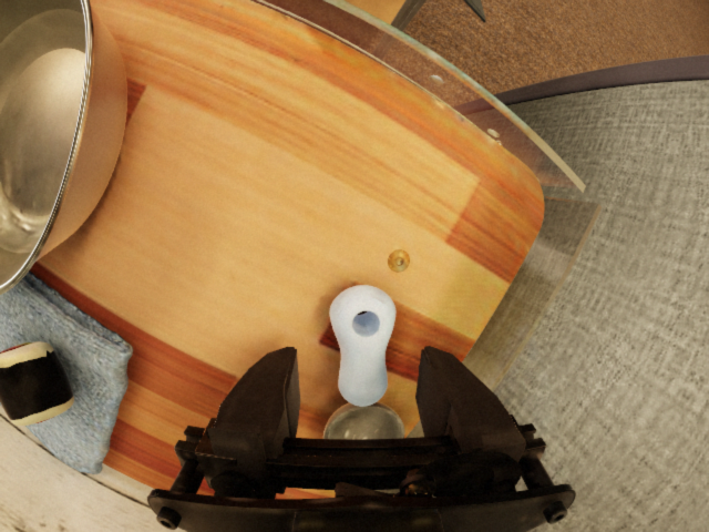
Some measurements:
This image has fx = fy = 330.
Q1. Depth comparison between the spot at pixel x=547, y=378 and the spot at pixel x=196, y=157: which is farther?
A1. The spot at pixel x=547, y=378.

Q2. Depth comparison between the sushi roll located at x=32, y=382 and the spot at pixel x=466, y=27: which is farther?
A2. The spot at pixel x=466, y=27.

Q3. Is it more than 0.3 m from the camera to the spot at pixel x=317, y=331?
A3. No.

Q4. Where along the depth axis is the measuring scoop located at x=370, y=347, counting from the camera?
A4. 0.110 m.

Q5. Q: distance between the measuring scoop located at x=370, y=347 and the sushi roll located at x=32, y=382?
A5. 0.133 m.

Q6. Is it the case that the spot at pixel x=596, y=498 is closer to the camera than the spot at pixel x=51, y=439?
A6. Yes.

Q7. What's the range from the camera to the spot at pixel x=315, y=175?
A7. 0.113 m.

